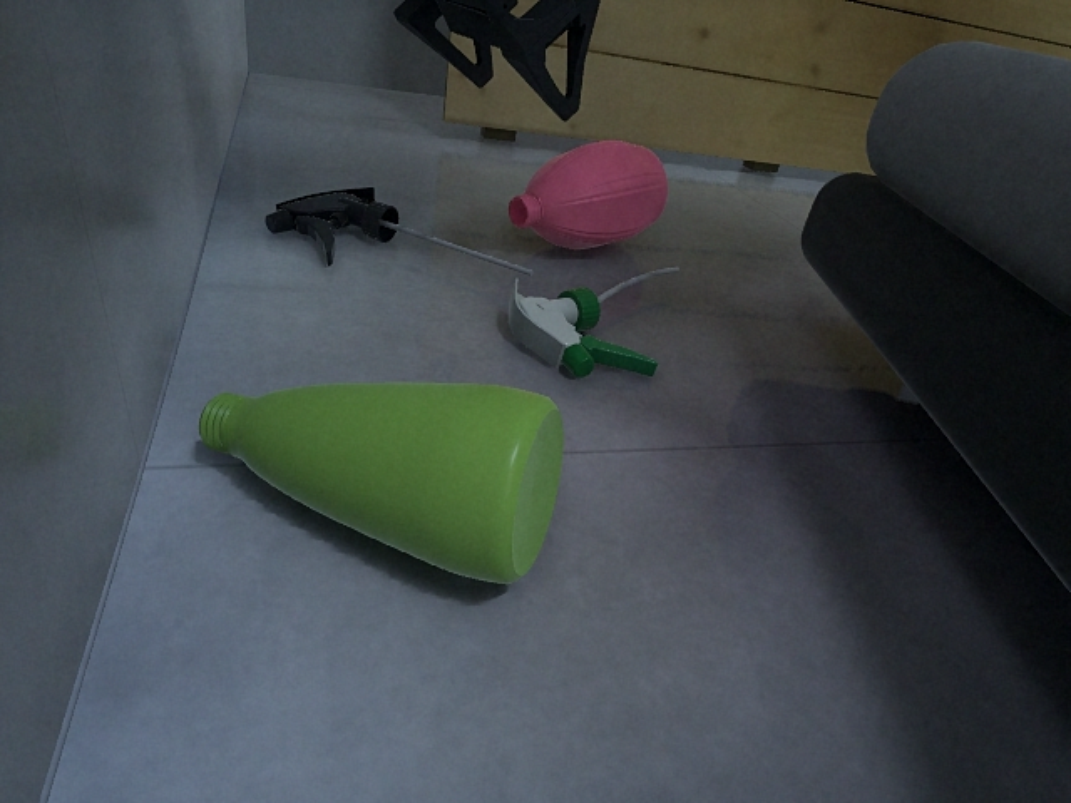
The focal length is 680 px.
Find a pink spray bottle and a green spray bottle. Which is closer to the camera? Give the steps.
Pink spray bottle: pixel (613, 174), depth ≈ 53.1 cm
Green spray bottle: pixel (442, 450), depth ≈ 22.7 cm
Comparison: 22.7 < 53.1
Answer: green spray bottle
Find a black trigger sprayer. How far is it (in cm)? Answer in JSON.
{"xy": [330, 216], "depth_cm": 51.0}
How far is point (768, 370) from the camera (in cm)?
45.4
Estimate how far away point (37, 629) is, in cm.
17.9
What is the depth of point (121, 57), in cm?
27.9
